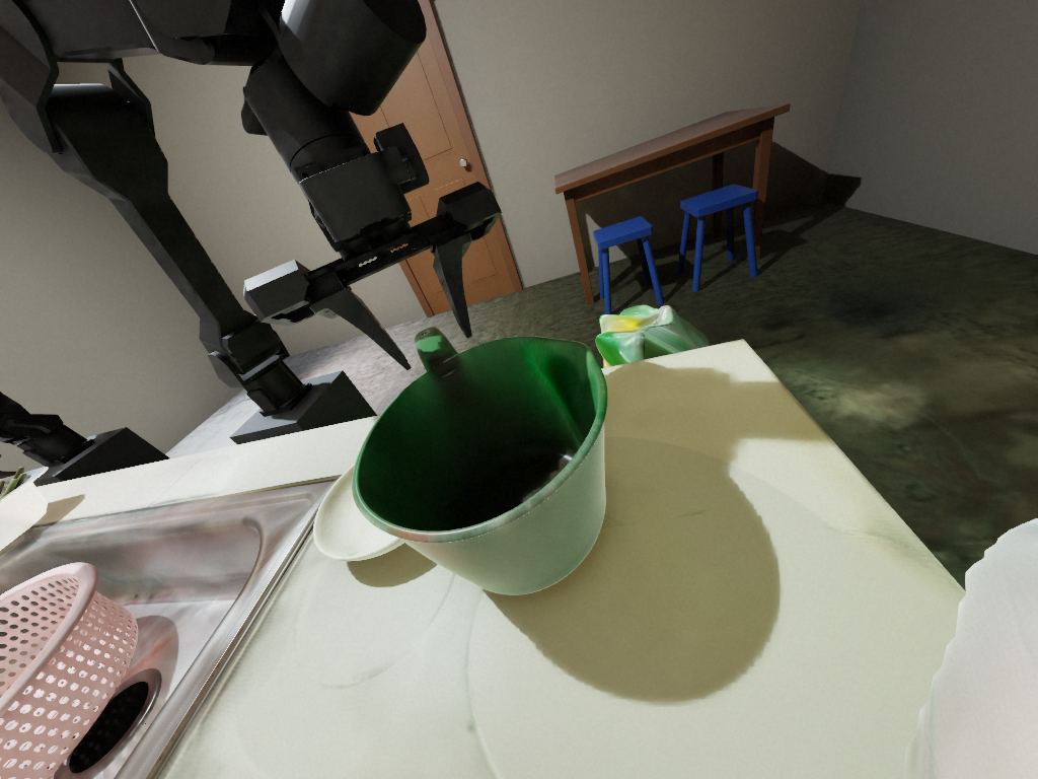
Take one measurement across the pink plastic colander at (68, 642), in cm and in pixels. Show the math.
Actual size ≈ 20.2 cm
Endpoints: (68, 563), (68, 754)
Size in pixels = 754 − 563 = 191 px
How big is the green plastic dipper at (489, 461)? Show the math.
Actual size ≈ 14.1 cm
Endpoints: (359, 450), (605, 472)
Size in pixels = √((605 − 359)² + (472 − 450)²) = 247 px
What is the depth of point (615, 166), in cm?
168.2
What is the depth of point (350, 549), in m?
0.252
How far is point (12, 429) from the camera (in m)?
0.632
